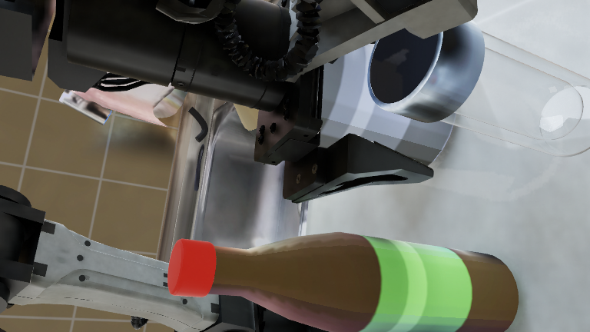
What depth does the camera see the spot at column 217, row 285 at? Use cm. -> about 26.0cm
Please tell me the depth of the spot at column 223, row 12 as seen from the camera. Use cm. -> about 19.3cm
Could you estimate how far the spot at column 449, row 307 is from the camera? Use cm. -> about 31.3cm
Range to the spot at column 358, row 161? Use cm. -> about 21.9cm
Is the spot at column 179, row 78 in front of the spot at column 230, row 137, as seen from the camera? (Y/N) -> Y
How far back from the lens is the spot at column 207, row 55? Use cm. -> about 21.8cm
